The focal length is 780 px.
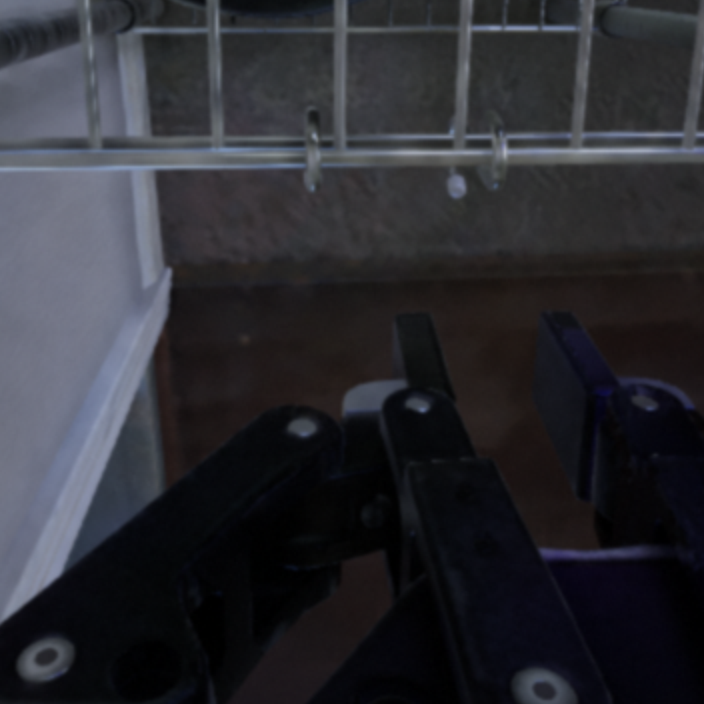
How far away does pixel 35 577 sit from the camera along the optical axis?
1.471 feet

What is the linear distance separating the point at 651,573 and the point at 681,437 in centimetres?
2.9

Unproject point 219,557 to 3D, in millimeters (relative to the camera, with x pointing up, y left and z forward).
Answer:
(-23, 16, 101)

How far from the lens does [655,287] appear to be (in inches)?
34.05

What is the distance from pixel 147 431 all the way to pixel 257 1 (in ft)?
1.643

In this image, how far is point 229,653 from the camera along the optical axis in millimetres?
109

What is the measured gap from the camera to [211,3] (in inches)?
6.75

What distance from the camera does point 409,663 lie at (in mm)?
86

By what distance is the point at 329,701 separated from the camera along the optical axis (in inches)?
3.23

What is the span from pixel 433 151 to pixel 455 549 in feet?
0.414

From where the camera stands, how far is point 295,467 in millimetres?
113

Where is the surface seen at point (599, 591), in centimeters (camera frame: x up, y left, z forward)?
(-2.6, -2.8, 9.4)

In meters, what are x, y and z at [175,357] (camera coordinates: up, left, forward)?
(0.002, 0.192, 0.872)

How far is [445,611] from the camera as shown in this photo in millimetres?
83

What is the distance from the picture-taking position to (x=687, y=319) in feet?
2.905
